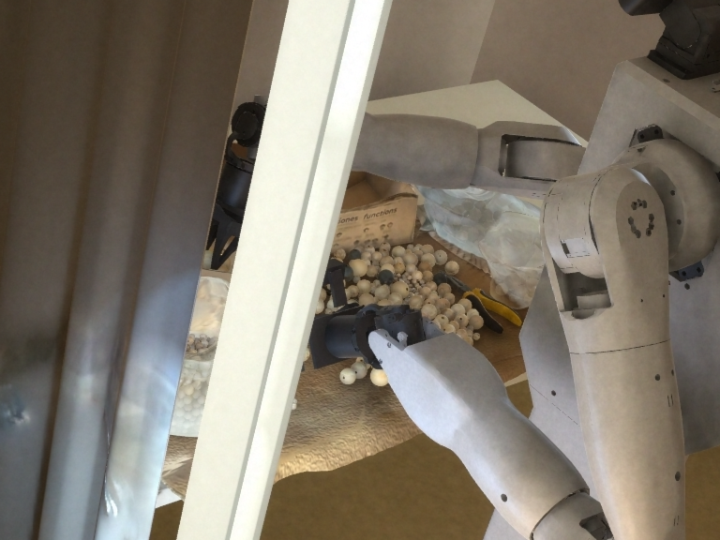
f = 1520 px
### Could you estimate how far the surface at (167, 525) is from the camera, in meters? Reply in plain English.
The depth of the surface at (167, 525) is 3.06 metres.

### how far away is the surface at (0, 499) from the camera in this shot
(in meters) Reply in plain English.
The surface at (0, 499) has a depth from the camera of 2.17 metres.

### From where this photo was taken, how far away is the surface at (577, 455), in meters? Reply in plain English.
Looking through the camera, the surface at (577, 455) is about 2.01 metres away.

